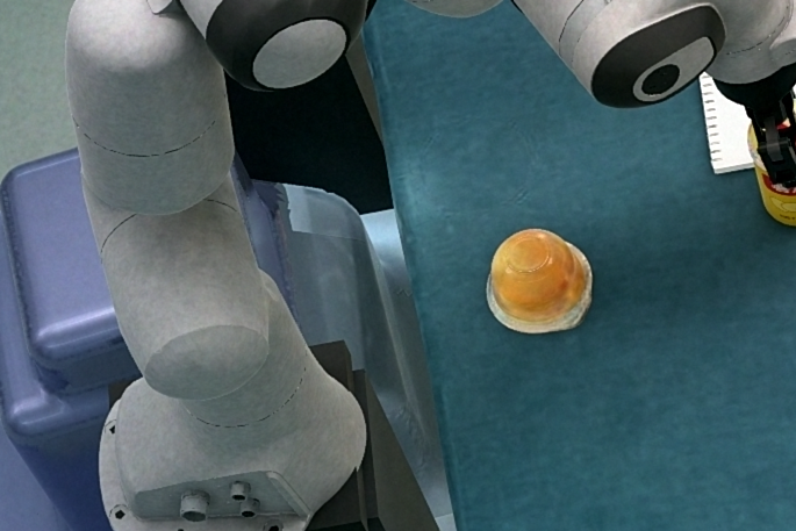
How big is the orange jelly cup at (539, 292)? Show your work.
Real span ≈ 8.7 cm
Edges: (539, 229), (539, 333)
Span in pixels = 333 - 229 = 104 px
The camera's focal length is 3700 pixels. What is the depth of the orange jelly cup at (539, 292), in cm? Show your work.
Distance from the camera = focal length · real span / span in pixels = 3700 · 8.7 / 104 = 309.5 cm
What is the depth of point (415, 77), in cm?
322.0
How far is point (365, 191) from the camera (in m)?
3.524
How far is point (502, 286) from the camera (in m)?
3.059
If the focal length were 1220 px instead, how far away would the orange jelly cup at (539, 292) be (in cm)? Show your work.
Distance from the camera = focal length · real span / span in pixels = 1220 · 8.7 / 104 = 102.1 cm
